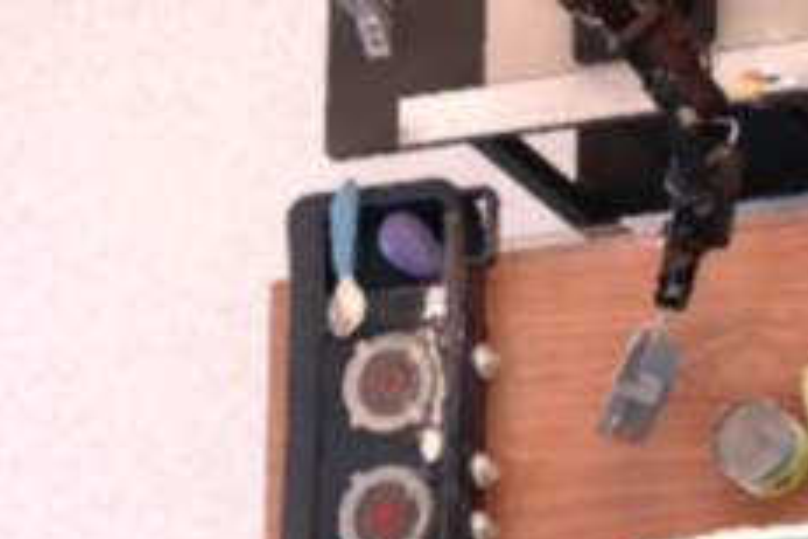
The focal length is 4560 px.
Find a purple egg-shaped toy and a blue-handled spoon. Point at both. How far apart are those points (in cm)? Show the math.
Purple egg-shaped toy: pixel (414, 236), depth: about 368.1 cm
Blue-handled spoon: pixel (344, 208), depth: about 369.9 cm
Difference in the image plane: about 6.2 cm
Depth difference = 369.9 - 368.1 = 1.8 cm
Total distance = sqrt(difference in the image plane^2 + depth difference^2) = sqrt(6.2^2 + 1.8^2) = 6.5 cm
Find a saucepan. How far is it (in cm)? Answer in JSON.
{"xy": [641, 372], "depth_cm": 348.7}
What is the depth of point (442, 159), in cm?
454.2
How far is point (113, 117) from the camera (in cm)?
470.2
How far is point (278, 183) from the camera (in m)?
4.61
